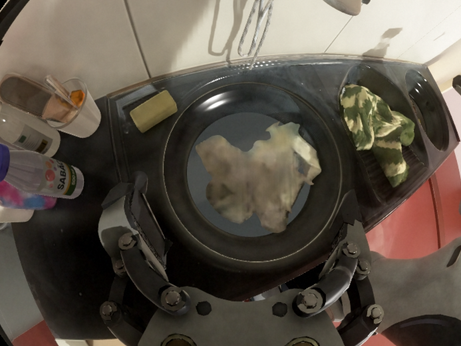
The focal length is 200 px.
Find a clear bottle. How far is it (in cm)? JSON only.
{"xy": [25, 172], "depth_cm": 15.6}
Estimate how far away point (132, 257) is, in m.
0.06
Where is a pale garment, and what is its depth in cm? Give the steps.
Position in the image: (275, 179)
Edges: (254, 142), (274, 232)
Size in the image = √((274 − 254)² + (232 − 142)²) = 92 px
Physical size ≈ 24.4 cm
Depth = focal length × physical size / size in the image = 200 × 24.4 / 92 = 53.0 cm
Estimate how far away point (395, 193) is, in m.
0.47
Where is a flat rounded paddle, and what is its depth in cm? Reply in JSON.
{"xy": [32, 92], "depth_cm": 18.9}
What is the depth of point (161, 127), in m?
0.38
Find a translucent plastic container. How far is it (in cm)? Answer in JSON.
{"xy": [86, 115], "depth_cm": 27.1}
